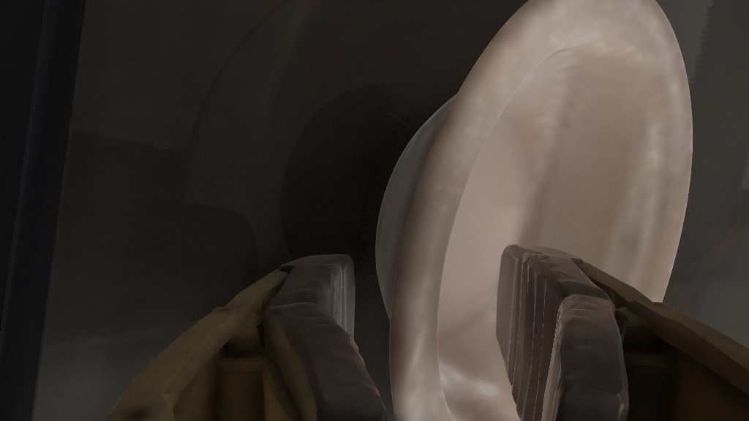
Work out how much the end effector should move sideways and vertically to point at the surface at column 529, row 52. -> right by 0.9 in, then up by 2.1 in
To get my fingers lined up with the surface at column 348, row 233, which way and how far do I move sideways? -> left by 0.8 in
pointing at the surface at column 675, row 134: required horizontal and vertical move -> right by 3.4 in, then up by 0.9 in
